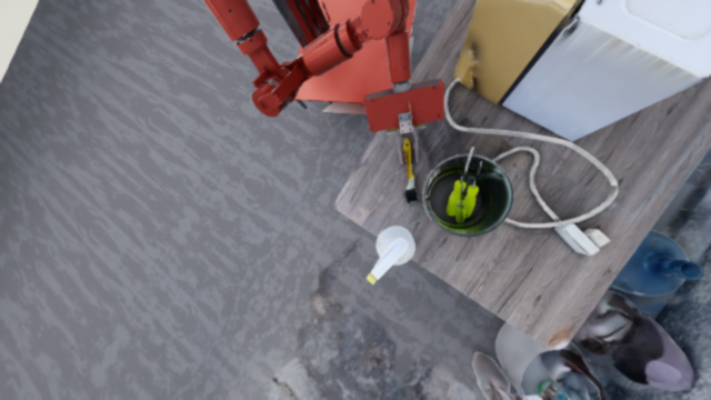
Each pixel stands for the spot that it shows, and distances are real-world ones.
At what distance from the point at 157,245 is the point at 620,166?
240.9 cm

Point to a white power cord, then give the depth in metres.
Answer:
[613,192], 0.472 metres

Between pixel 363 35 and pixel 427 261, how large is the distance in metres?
0.515

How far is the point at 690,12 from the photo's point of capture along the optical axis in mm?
293

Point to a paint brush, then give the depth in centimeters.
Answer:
[411, 188], 59.8 centimeters

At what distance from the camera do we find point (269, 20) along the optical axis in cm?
158.9

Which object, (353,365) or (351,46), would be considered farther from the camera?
(353,365)

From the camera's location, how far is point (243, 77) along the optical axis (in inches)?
63.35

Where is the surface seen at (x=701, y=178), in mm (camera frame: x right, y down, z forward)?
(1370, -86, 904)

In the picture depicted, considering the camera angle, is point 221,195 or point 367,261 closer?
point 367,261

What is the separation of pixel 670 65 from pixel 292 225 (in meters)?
1.441

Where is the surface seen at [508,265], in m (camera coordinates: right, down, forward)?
(0.363, 0.154, 0.542)

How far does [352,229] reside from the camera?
4.411 feet

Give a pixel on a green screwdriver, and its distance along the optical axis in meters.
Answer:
(453, 201), 0.520 meters

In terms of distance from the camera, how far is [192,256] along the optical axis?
1608mm

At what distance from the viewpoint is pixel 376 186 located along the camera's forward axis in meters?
0.631

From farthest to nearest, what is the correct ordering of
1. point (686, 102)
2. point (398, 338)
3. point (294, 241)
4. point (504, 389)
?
point (294, 241)
point (398, 338)
point (504, 389)
point (686, 102)

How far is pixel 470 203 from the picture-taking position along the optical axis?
0.515 metres

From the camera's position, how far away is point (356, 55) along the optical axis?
1.118m

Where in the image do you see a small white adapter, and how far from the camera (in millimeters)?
(599, 239), 478 millimeters

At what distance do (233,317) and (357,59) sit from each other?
1.701m
